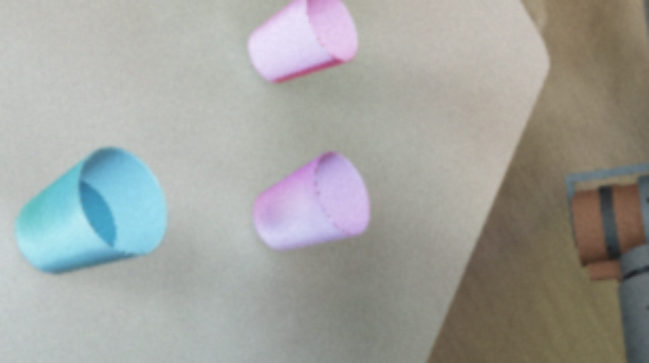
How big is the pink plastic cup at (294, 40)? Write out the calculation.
Physical size: about 10.3 cm
Opposite edges: (251, 63), (348, 14)
Apparent size = sqrt((348 - 251)^2 + (63 - 14)^2) = 109 px
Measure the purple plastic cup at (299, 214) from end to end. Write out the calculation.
Physical size: about 10.2 cm
Opposite edges: (260, 234), (363, 183)
Apparent size = sqrt((363 - 260)^2 + (234 - 183)^2) = 115 px
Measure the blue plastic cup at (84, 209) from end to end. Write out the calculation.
Physical size: about 9.9 cm
Opposite edges: (14, 225), (162, 193)
Apparent size = sqrt((162 - 14)^2 + (225 - 193)^2) = 151 px
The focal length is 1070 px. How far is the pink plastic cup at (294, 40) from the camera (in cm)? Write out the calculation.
Distance from the camera = focal length * physical size / apparent size = 1070 * 10.3 / 109 = 101.1 cm
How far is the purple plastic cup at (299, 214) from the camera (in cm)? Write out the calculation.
Distance from the camera = focal length * physical size / apparent size = 1070 * 10.2 / 115 = 94.9 cm
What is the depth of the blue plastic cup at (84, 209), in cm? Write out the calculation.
Distance from the camera = focal length * physical size / apparent size = 1070 * 9.9 / 151 = 70.2 cm
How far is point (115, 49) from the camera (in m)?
0.86
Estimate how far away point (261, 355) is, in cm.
89.1
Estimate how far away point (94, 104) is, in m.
0.82
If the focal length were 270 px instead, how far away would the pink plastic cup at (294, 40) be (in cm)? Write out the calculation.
Distance from the camera = focal length * physical size / apparent size = 270 * 10.3 / 109 = 25.5 cm
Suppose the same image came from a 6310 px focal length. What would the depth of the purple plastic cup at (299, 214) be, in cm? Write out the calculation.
Distance from the camera = focal length * physical size / apparent size = 6310 * 10.2 / 115 = 559.7 cm
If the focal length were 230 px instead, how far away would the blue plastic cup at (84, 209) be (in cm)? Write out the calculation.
Distance from the camera = focal length * physical size / apparent size = 230 * 9.9 / 151 = 15.1 cm
